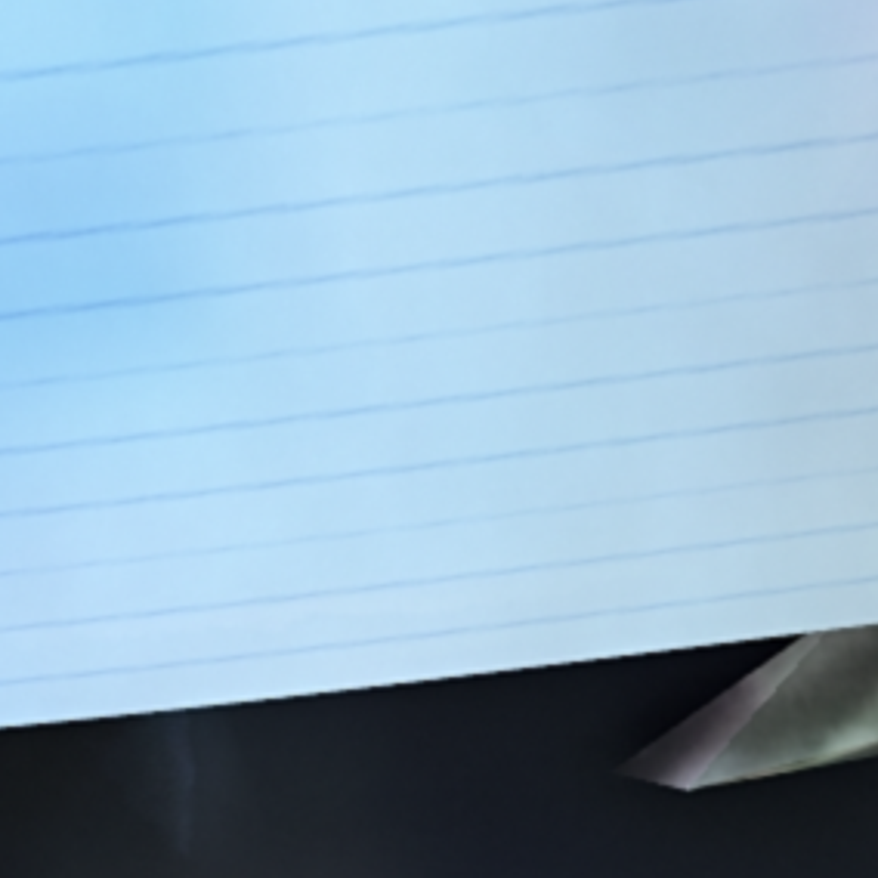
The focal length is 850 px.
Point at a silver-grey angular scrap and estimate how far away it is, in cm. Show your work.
Pixel: (864, 703)
Opposite edges: (785, 649), (806, 768)
Size in pixels = sqrt((806 - 785)^2 + (768 - 649)^2) = 121 px
True size ≈ 2.0 cm
Depth = focal length * true size / size in pixels = 850 * 2.0 / 121 = 14.0 cm
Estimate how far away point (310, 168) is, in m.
0.088
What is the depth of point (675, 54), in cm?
8.6
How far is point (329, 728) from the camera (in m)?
0.158
